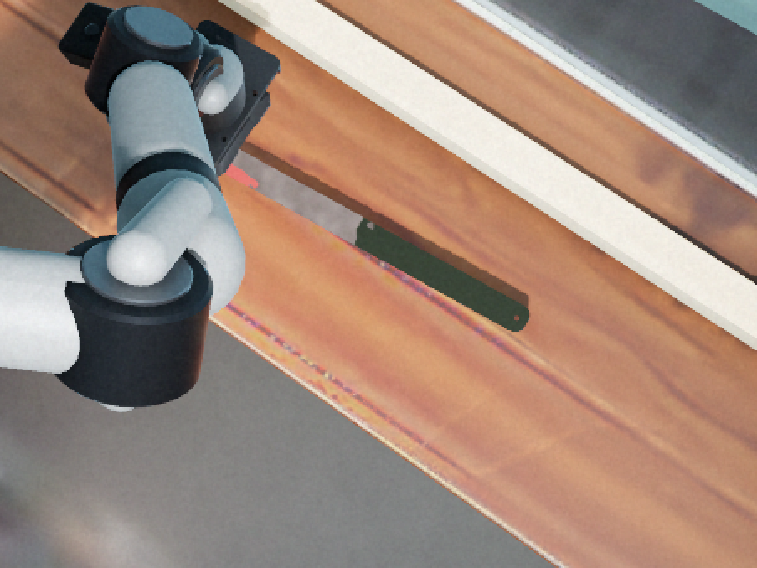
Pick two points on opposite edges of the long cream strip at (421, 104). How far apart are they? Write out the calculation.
Real size ≈ 3.8 cm
Edge pixels: (409, 123), (437, 80)
Apparent size = √((437 − 409)² + (123 − 80)²) = 51 px
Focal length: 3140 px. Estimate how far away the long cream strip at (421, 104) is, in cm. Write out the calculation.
Distance from the camera = focal length × real size / apparent size = 3140 × 3.8 / 51 = 234.0 cm
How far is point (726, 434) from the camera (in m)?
2.200
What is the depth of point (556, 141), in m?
2.291
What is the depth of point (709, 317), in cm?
222.7
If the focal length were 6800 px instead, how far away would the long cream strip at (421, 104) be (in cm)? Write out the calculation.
Distance from the camera = focal length × real size / apparent size = 6800 × 3.8 / 51 = 506.7 cm
